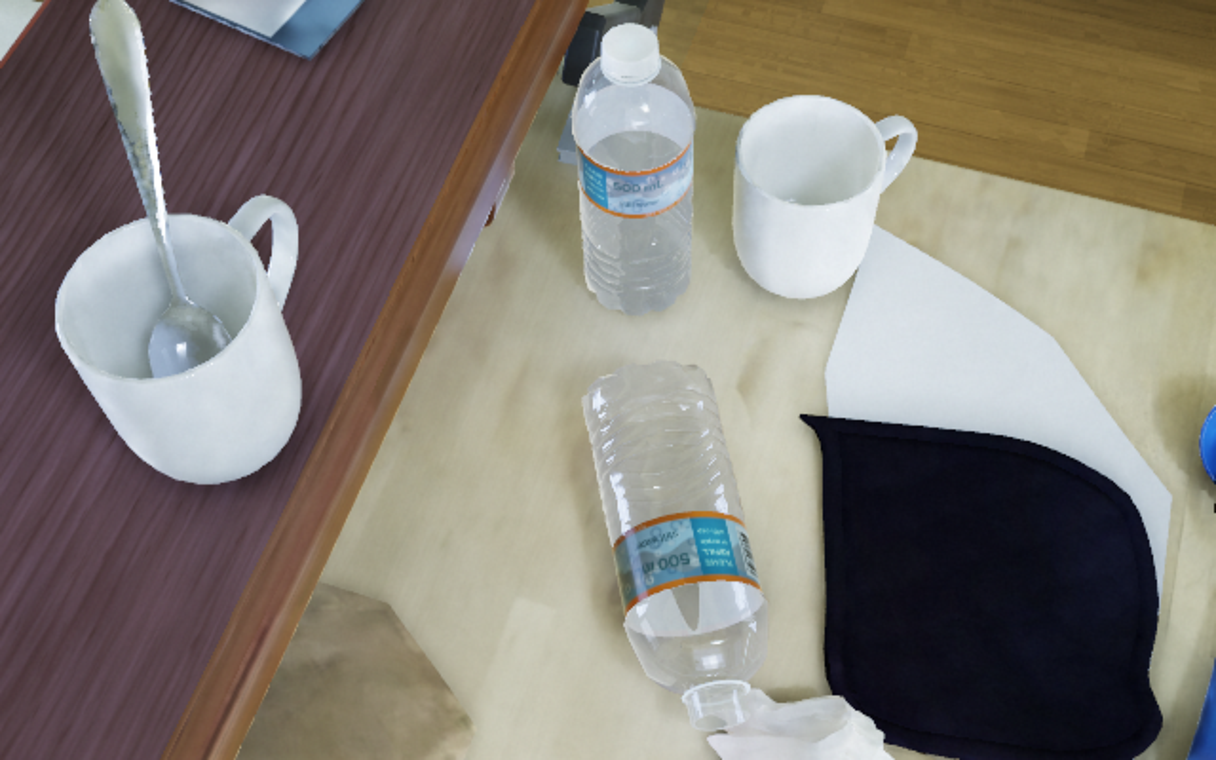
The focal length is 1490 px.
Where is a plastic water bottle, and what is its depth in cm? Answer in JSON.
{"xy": [648, 137], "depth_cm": 74.8}
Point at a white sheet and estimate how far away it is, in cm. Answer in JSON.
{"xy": [937, 348], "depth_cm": 86.1}
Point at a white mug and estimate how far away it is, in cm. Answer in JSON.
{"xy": [797, 234], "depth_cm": 81.5}
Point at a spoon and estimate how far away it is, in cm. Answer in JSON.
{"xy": [124, 59], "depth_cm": 56.7}
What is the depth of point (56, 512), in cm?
64.8
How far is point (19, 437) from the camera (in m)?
0.669
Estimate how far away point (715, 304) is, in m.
0.886
